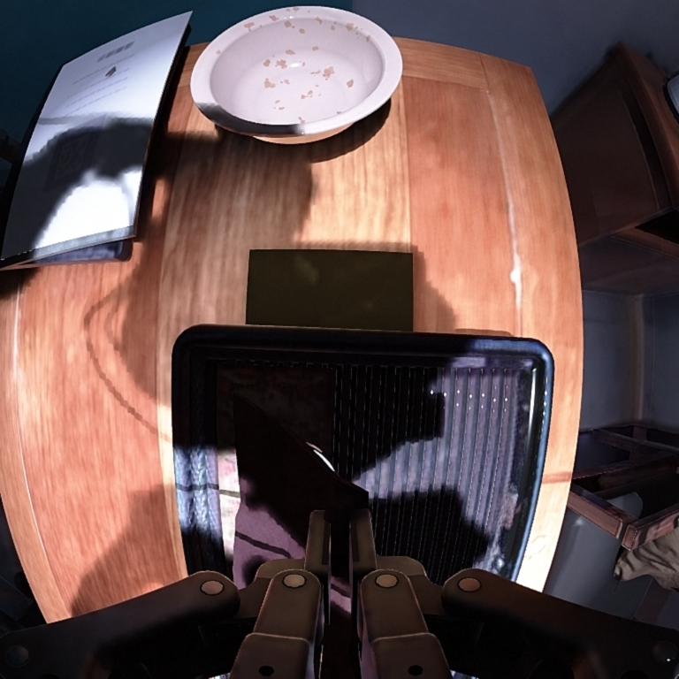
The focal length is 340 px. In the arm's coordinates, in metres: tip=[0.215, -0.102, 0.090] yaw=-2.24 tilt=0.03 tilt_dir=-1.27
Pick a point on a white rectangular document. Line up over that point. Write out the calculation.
White rectangular document: at (54, 171)
Spot straight below the gripper: (337, 449)
Offset right in the picture ≈ -0.296 m
Offset up in the picture ≈ 0.247 m
Picture right, in the arm's axes = (cos(yaw), sin(yaw)) = (cos(-2.24), sin(-2.24)) = (-0.620, -0.784)
Picture up, in the arm's axes = (-sin(yaw), cos(yaw)) = (0.784, -0.620)
Move = offset right × picture right + offset up × picture up = -0.296 × (-0.620, -0.784) + 0.247 × (0.784, -0.620) = (0.377, 0.079) m
New position = tip + move = (0.215, -0.102) + (0.377, 0.079) = (0.592, -0.023) m
Length of the move = √(0.377² + 0.079²) = 0.385 m
Already lined up (within 0.02 m)? 0.385 ≥ 0.02, so no
